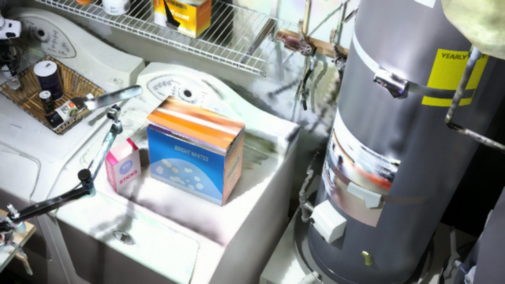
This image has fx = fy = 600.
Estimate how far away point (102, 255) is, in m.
2.134
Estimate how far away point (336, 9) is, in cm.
217.0
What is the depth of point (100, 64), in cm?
239.9
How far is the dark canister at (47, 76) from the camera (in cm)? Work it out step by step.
Actual size ≈ 16.3 cm
Opposite edges: (42, 60), (55, 101)
Size in pixels = √((55 - 42)² + (101 - 60)²) = 43 px
Distance from the camera = focal length × actual size / size in pixels = 600 × 16.3 / 43 = 227.4 cm
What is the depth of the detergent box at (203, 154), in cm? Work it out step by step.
Actual size ≈ 35.0 cm
Opposite edges: (146, 133), (241, 168)
Size in pixels = √((241 - 146)² + (168 - 133)²) = 101 px
Distance from the camera = focal length × actual size / size in pixels = 600 × 35.0 / 101 = 207.9 cm
